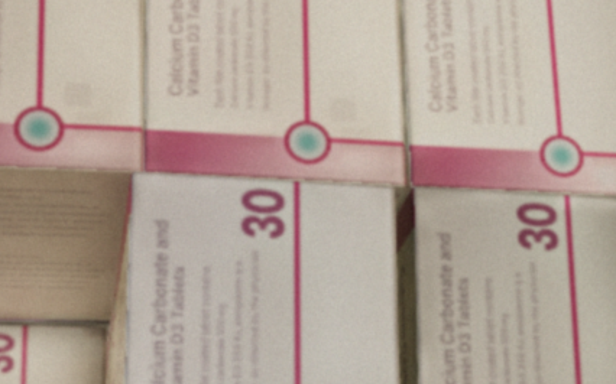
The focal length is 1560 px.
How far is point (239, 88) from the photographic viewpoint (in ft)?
0.999

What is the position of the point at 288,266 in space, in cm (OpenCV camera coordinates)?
(-0.4, 1.4, 29.2)

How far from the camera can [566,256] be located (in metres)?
0.303

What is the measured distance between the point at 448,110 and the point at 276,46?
0.118 feet

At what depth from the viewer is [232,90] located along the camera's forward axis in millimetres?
304

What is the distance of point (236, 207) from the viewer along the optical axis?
0.295m

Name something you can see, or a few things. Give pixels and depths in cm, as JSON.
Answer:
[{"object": "medicine box", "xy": [210, 277], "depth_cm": 28.9}]

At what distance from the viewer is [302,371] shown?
28.5cm

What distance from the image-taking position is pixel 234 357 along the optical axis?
0.932 feet

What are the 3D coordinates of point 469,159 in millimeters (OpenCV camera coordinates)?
(32, -6, 307)

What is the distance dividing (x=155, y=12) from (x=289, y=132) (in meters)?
0.035

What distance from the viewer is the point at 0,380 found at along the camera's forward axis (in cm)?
37.0

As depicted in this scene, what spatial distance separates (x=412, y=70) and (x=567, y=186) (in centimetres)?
3.9

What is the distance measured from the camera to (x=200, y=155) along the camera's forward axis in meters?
0.298

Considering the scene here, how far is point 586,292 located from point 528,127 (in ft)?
0.117
